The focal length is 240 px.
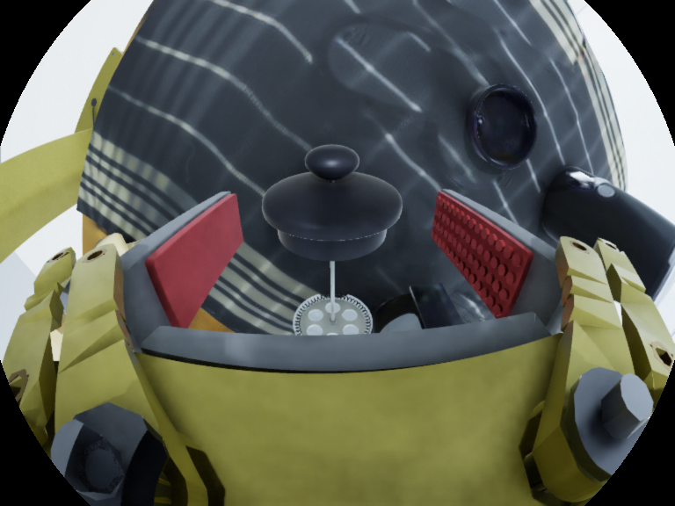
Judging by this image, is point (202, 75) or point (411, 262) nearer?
point (202, 75)

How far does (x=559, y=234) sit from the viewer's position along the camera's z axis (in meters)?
0.151

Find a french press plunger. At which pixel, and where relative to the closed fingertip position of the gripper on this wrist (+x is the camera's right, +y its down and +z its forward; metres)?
[329,204], offset (-0.003, 0.000, -0.006)

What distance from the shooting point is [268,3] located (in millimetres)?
88

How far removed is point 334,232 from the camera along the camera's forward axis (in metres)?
0.095

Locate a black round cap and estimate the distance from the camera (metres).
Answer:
(504,146), 0.138 metres

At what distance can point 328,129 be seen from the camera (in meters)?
0.139

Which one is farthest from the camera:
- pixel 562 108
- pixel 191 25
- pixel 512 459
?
pixel 562 108

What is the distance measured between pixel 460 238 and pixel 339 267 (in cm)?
12.5

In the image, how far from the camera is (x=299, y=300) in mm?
211

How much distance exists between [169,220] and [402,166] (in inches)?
7.19

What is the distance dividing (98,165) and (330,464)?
0.254 meters

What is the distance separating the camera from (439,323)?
0.142 meters

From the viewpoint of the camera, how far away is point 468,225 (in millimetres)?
72

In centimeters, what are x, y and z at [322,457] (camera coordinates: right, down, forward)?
(-0.1, 1.5, 1.3)

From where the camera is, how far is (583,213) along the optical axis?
4.62 inches

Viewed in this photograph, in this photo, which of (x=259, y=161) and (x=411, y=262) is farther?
(x=411, y=262)

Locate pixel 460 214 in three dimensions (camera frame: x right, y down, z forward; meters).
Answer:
(0.041, -0.013, 0.075)

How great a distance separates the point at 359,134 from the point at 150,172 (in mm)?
156
